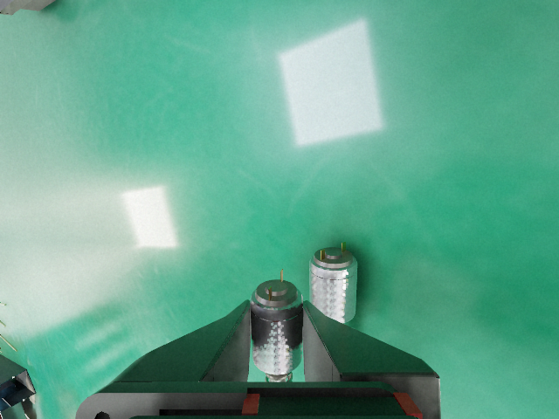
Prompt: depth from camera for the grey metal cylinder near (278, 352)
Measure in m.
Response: 0.137

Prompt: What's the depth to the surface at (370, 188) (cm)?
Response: 16.8

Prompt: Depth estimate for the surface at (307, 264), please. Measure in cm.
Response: 20.6

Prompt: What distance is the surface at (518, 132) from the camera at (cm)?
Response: 12.7

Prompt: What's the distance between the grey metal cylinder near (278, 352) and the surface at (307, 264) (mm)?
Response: 74

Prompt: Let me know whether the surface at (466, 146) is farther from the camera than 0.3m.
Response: no

